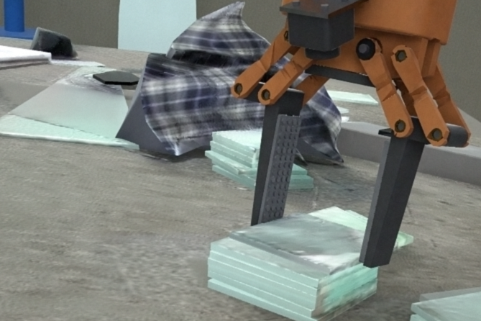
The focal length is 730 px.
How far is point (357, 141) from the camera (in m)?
0.72
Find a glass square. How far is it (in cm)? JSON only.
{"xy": [338, 248], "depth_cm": 38.1}
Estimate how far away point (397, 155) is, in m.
0.35
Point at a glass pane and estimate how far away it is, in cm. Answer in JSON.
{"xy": [231, 165], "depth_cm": 59.1}
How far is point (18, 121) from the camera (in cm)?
69.2
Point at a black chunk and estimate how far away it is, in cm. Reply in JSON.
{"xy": [66, 50], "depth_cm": 112.4}
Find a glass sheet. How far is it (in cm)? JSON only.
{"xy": [55, 108], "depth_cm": 76.8}
